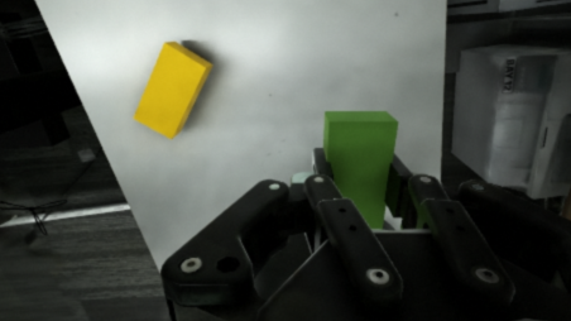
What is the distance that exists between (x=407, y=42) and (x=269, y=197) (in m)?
0.18

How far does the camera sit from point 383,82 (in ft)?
0.78

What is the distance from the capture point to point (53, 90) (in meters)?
0.70

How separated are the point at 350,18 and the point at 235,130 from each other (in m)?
0.13

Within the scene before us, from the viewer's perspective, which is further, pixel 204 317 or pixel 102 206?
pixel 102 206

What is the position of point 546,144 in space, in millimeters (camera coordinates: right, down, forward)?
(686, -42, 772)

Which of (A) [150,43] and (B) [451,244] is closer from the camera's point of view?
(B) [451,244]

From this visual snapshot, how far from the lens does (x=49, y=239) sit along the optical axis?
4.569ft

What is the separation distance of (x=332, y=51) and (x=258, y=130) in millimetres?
88

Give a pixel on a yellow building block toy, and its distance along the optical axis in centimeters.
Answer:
(166, 85), 22.3 centimeters

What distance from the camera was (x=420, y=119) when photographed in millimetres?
250

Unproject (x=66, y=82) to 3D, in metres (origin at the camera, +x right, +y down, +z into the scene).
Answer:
(-0.525, -0.186, 0.739)

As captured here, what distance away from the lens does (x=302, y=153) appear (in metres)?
0.27

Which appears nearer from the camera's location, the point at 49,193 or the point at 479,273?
the point at 479,273

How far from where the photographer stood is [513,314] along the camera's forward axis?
0.07 metres

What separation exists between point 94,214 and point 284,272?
1.37 metres

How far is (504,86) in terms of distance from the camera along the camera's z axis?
801mm

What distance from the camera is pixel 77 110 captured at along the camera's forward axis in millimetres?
1141
